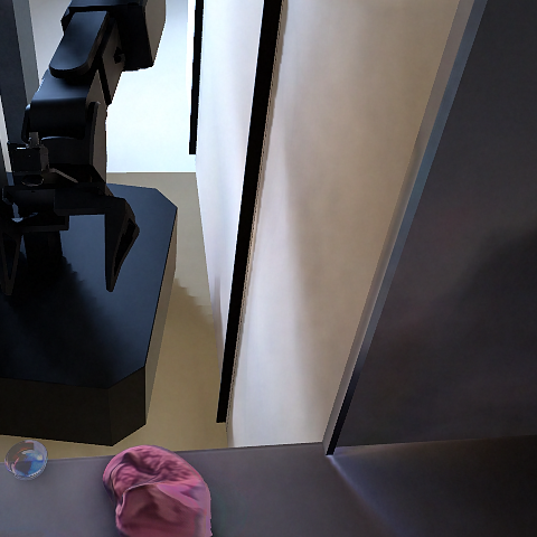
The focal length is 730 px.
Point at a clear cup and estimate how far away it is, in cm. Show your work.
Location: (29, 458)
Endpoints: (11, 474), (42, 443)
Size in pixels = sqrt((42 - 11)**2 + (474 - 443)**2) = 44 px
Physical size ~ 4.0 cm
Depth = focal length * physical size / size in pixels = 730 * 4.0 / 44 = 66.4 cm
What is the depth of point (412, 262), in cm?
56.3
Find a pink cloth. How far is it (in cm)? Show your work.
Location: (144, 477)
Endpoints: (106, 491), (208, 491)
Size in pixels = 208 - 106 = 102 px
Physical size ~ 9.8 cm
Depth = focal length * physical size / size in pixels = 730 * 9.8 / 102 = 70.1 cm
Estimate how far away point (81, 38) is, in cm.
81.2
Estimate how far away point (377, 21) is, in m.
0.563
